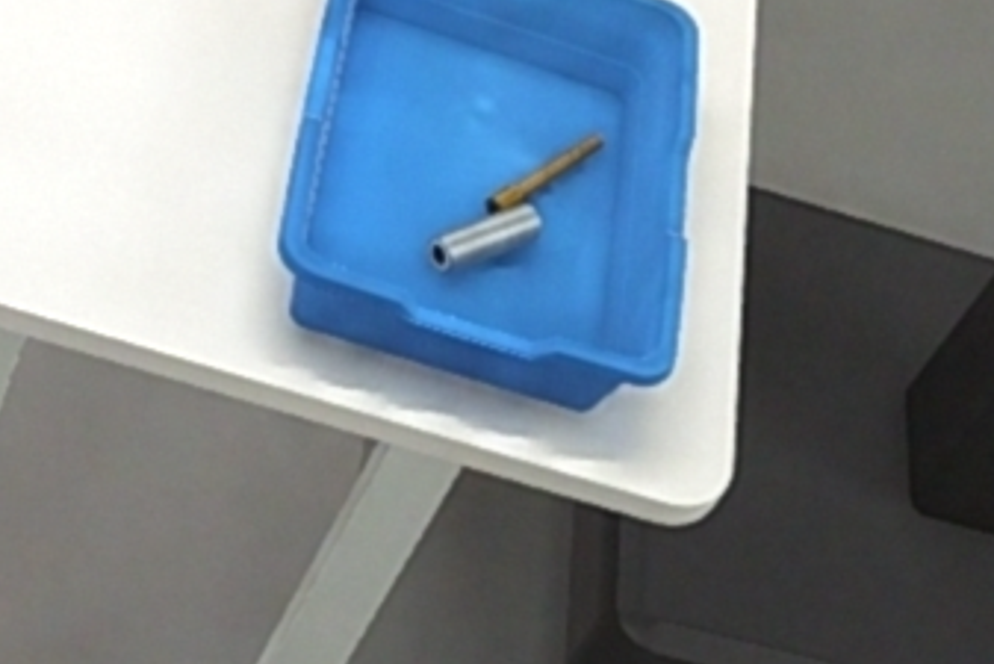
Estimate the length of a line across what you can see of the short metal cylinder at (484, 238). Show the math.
Actual size: about 7.5 cm
Opposite edges: (427, 259), (539, 218)
Size in pixels = sqrt((539 - 427)^2 + (259 - 218)^2) = 119 px
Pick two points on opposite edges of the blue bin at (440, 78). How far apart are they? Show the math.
Actual size: about 24.1 cm
Opposite edges: (301, 111), (684, 207)
Size in pixels = sqrt((684 - 301)^2 + (207 - 111)^2) = 395 px
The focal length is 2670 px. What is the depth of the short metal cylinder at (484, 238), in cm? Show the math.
Distance from the camera = focal length * actual size / size in pixels = 2670 * 7.5 / 119 = 168.3 cm
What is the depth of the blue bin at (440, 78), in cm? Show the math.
Distance from the camera = focal length * actual size / size in pixels = 2670 * 24.1 / 395 = 162.9 cm
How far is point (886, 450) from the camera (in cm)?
241.7
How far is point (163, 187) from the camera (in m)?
1.57
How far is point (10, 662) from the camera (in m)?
2.17
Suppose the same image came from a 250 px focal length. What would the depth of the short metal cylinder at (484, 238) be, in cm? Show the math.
Distance from the camera = focal length * actual size / size in pixels = 250 * 7.5 / 119 = 15.8 cm
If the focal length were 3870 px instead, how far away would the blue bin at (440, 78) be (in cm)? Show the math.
Distance from the camera = focal length * actual size / size in pixels = 3870 * 24.1 / 395 = 236.1 cm
